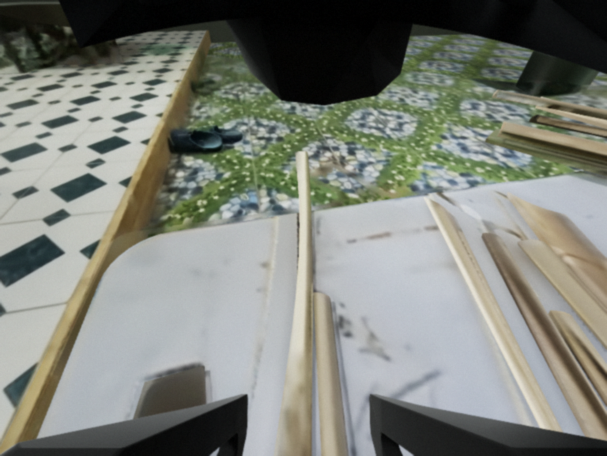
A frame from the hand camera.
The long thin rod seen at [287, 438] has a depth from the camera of 112 mm.
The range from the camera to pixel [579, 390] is 124 mm.
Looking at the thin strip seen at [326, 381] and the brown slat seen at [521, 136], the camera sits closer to the thin strip.
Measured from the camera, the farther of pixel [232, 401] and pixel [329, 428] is pixel [329, 428].
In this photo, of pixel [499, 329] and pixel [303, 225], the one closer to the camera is pixel [499, 329].
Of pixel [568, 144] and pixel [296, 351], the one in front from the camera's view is pixel [296, 351].
